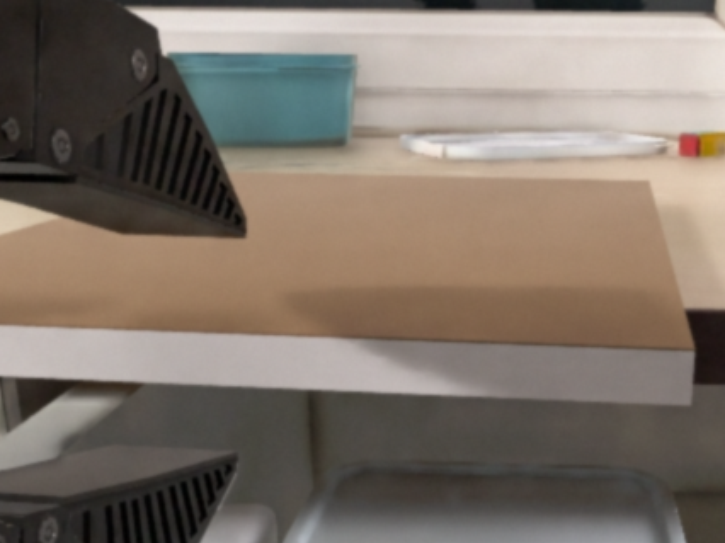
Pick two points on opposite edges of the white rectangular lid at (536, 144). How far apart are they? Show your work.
True span ≈ 18.6 cm
Edge pixels: (403, 148), (667, 141)
Span in pixels = √((667 − 403)² + (148 − 141)²) = 264 px
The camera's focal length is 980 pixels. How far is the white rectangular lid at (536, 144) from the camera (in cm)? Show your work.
Depth = focal length × true span ÷ span in pixels = 980 × 18.6 ÷ 264 = 69.0 cm
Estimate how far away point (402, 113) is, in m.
0.82
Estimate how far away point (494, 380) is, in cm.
19.5
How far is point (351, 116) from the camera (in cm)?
75.6
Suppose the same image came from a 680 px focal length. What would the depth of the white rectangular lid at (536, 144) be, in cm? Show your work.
Depth = focal length × true span ÷ span in pixels = 680 × 18.6 ÷ 264 = 47.9 cm
